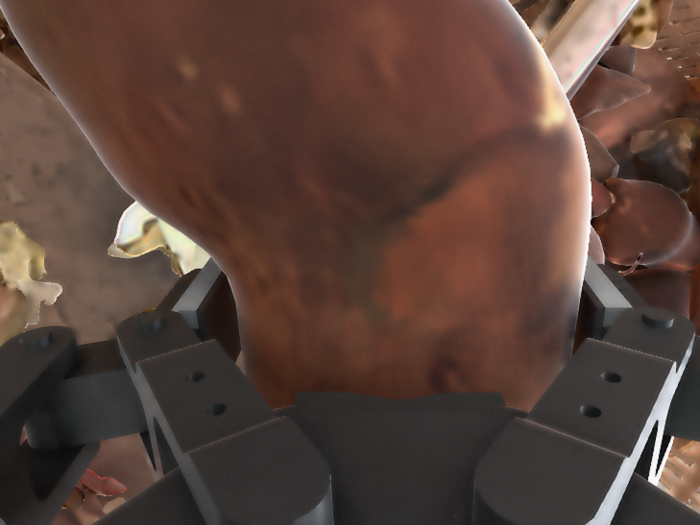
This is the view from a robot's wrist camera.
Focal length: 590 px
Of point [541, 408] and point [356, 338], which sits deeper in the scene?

point [356, 338]

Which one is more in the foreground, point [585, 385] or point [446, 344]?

point [585, 385]

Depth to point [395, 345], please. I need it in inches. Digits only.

4.1

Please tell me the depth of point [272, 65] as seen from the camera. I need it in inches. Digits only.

3.7

